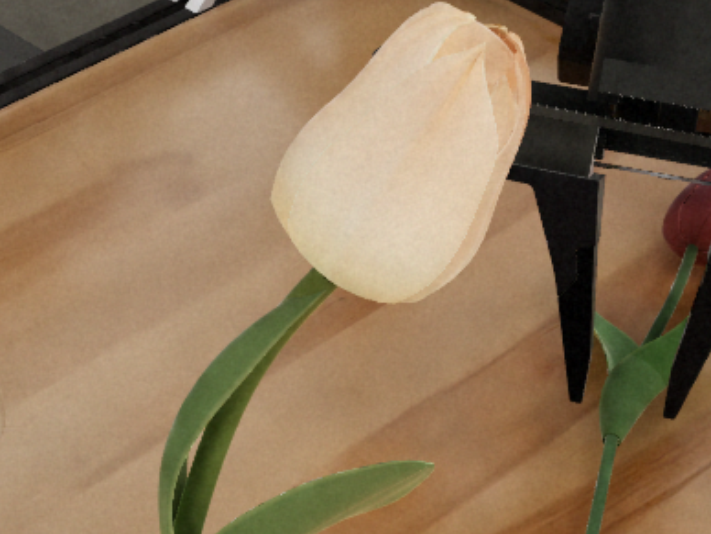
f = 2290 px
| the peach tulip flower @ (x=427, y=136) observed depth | 32.8 cm. |
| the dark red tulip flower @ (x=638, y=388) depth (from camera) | 74.2 cm. |
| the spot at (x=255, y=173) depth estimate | 85.9 cm. |
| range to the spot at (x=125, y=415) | 74.4 cm. |
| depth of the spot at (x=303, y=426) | 74.5 cm. |
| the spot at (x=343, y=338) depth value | 78.3 cm. |
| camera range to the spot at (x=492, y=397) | 76.3 cm. |
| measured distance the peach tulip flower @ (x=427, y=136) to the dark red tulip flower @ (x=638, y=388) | 42.6 cm. |
